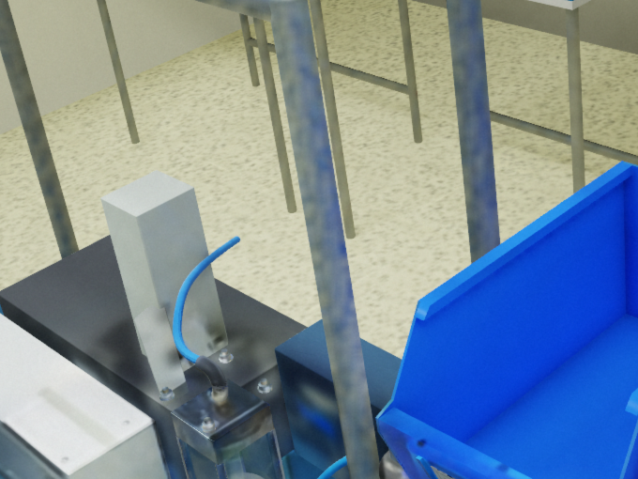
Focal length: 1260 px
The pneumatic press near x=245, y=448 sits 1121 millimeters from the camera.
The white box near x=79, y=434 sits 1343 millimeters from the camera.
Point x=179, y=282 sits 1357 millimeters from the camera.
Point x=395, y=409 sits 949 millimeters from the camera.
